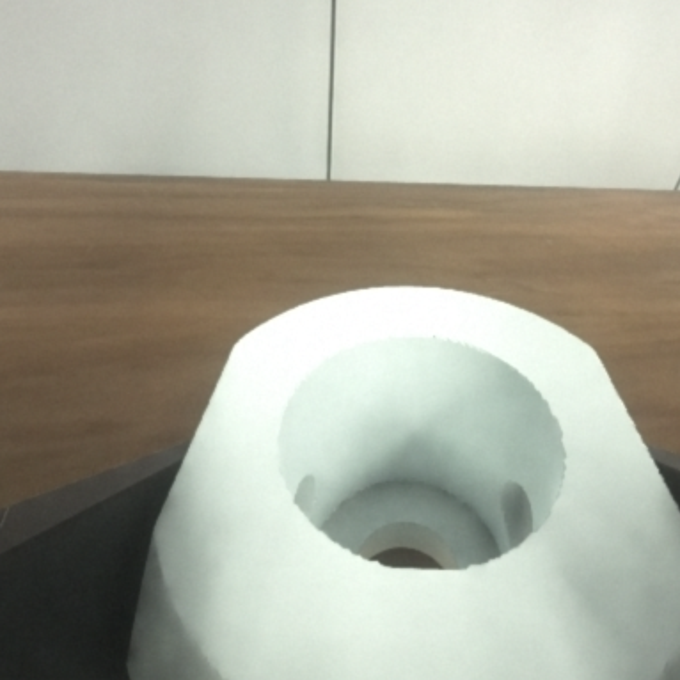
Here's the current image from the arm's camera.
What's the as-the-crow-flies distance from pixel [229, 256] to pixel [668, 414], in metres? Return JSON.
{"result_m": 0.257}
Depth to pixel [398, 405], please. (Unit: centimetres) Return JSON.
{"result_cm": 10.6}
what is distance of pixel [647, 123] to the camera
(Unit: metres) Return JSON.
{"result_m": 0.430}
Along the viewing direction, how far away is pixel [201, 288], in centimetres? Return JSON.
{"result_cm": 26.6}
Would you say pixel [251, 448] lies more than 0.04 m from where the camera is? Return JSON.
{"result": true}
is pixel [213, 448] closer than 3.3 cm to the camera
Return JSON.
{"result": false}
